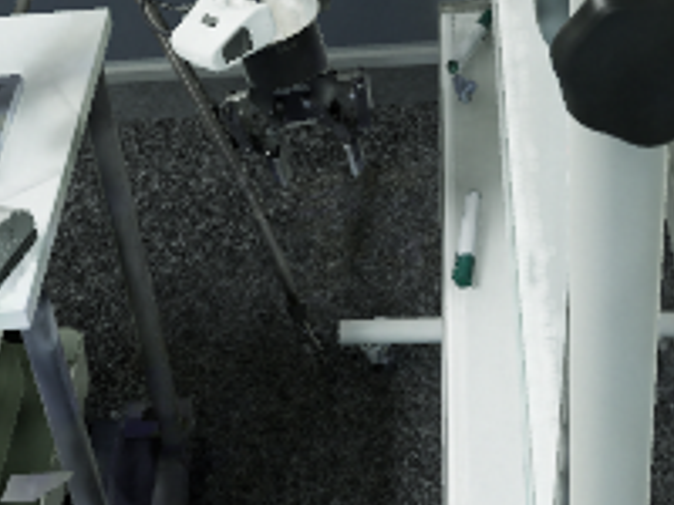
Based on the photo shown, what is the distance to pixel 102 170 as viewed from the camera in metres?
1.808

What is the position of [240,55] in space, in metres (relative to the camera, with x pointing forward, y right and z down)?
(1.197, -0.081, -0.166)

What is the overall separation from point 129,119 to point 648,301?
2.537m

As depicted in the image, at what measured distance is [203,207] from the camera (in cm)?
266.1

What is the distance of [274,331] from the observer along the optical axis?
235.3 cm

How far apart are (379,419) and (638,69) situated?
5.952 feet

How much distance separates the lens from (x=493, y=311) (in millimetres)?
1322

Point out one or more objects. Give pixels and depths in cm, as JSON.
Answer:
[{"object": "white board", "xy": [577, 250], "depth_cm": 46.7}]

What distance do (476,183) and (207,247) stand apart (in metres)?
1.138

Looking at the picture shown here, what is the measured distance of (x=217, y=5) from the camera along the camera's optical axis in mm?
1209

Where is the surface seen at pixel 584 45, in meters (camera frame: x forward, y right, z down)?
(0.374, 0.065, -0.054)

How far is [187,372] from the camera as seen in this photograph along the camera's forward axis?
229.5cm

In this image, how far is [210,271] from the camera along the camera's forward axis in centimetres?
250.2

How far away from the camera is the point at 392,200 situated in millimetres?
2617
